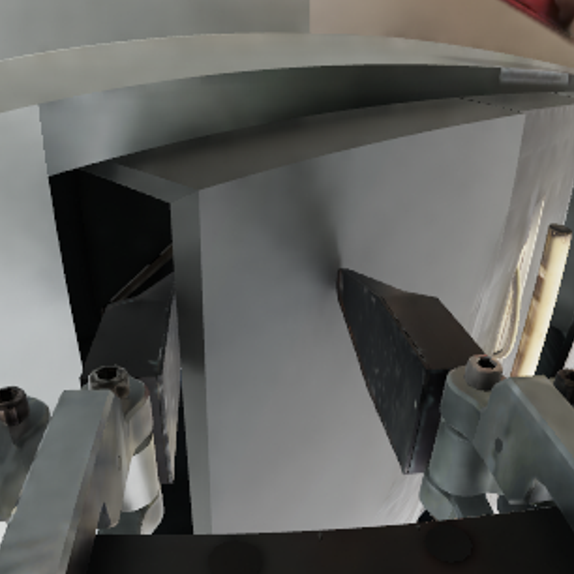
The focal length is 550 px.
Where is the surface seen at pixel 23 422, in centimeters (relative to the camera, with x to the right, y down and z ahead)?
(-3.2, 1.6, 6.0)

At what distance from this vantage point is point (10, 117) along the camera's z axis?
8.5 centimetres

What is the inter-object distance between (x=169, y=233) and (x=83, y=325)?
7.27 inches

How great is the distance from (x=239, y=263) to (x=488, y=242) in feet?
0.519

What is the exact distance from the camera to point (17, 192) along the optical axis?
91mm

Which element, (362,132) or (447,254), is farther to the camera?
(447,254)

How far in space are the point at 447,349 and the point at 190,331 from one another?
0.164 feet

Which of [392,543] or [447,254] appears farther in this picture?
[447,254]

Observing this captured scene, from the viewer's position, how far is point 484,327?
290 millimetres

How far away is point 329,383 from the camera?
0.154 meters

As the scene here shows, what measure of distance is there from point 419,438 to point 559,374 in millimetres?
25

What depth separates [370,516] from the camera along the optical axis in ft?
0.803

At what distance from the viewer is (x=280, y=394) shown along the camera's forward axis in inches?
5.32

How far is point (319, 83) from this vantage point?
148 millimetres

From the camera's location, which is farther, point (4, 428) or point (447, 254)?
point (447, 254)

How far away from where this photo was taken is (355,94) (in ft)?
0.533

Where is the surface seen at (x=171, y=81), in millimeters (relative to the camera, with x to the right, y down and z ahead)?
(-23, -44, 110)

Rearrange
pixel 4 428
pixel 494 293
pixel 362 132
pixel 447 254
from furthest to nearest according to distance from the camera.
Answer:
pixel 494 293
pixel 447 254
pixel 362 132
pixel 4 428

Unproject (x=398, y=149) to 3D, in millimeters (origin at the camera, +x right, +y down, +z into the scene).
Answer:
(29, -36, 139)

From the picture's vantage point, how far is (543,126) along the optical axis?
258mm

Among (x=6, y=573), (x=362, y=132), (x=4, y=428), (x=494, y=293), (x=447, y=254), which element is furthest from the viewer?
(x=494, y=293)

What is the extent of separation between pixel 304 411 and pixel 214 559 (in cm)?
10.8

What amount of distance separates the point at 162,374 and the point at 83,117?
0.178ft
